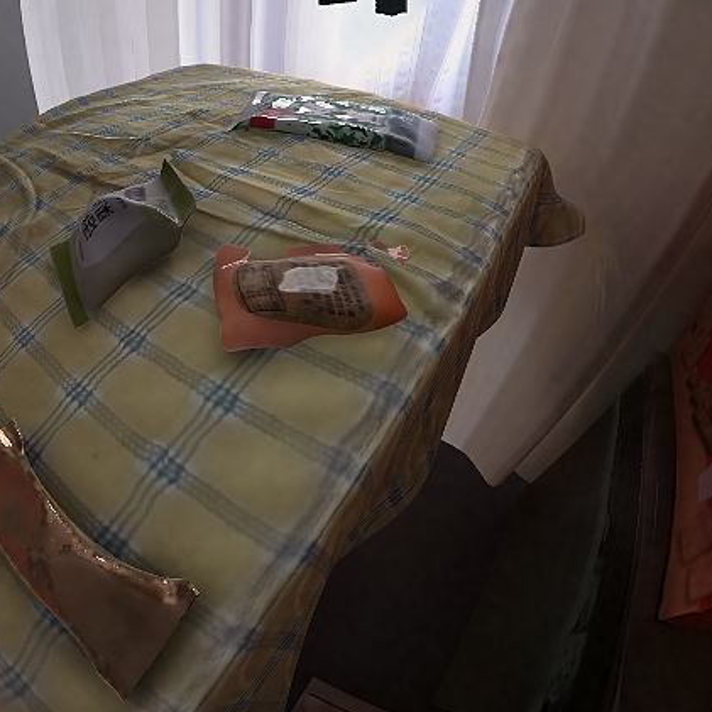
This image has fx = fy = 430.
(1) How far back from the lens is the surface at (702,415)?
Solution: approx. 30.4 cm
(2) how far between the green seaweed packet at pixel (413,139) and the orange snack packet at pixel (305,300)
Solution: approx. 17.7 cm
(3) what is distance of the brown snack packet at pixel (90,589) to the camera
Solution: approx. 7.9 cm
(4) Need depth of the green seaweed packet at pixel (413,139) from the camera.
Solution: approx. 26.0 cm
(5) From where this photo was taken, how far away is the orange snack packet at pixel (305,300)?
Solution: approx. 14.9 cm
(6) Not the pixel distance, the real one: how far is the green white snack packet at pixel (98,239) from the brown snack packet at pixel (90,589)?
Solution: approx. 14.3 cm
